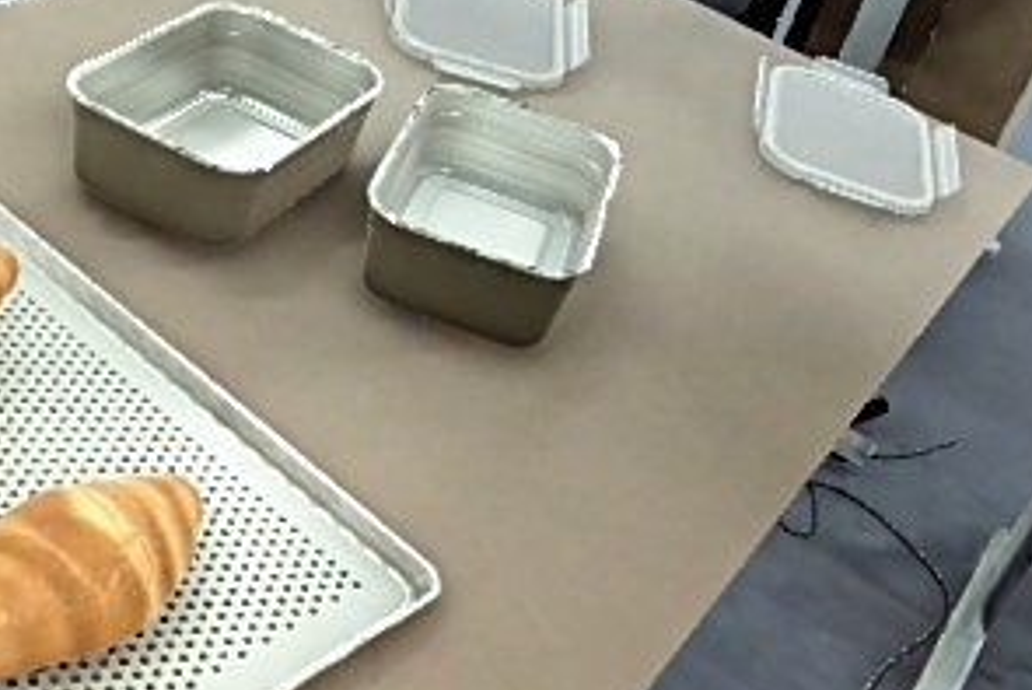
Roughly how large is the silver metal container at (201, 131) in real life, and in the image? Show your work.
Real span: about 15.6 cm
Opposite edges: (91, 61), (332, 175)
Span in pixels = sqrt((332 - 91)^2 + (175 - 61)^2) = 267 px
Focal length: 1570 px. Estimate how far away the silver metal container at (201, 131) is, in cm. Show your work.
Distance from the camera = focal length * real span / span in pixels = 1570 * 15.6 / 267 = 91.7 cm
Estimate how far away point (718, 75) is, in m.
1.26
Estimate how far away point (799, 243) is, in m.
1.07
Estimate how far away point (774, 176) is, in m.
1.14
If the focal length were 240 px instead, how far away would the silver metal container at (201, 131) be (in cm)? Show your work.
Distance from the camera = focal length * real span / span in pixels = 240 * 15.6 / 267 = 14.0 cm
